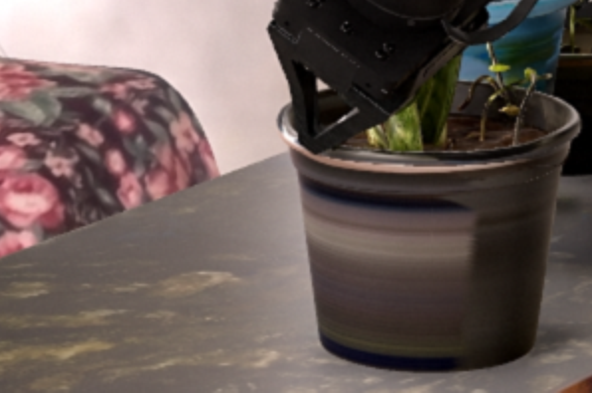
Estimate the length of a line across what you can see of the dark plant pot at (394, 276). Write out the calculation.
Actual span ≈ 11.9 cm
Edge pixels: (306, 242), (557, 192)
Span in the image = √((557 − 306)² + (242 − 192)²) = 256 px
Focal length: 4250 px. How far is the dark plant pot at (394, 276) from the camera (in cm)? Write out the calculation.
Distance from the camera = focal length × actual span / span in the image = 4250 × 11.9 / 256 = 197.6 cm
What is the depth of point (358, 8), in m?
1.842
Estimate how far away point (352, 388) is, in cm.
194.1
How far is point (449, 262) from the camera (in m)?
1.941
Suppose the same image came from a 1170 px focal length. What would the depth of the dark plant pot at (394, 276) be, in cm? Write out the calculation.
Distance from the camera = focal length × actual span / span in the image = 1170 × 11.9 / 256 = 54.4 cm
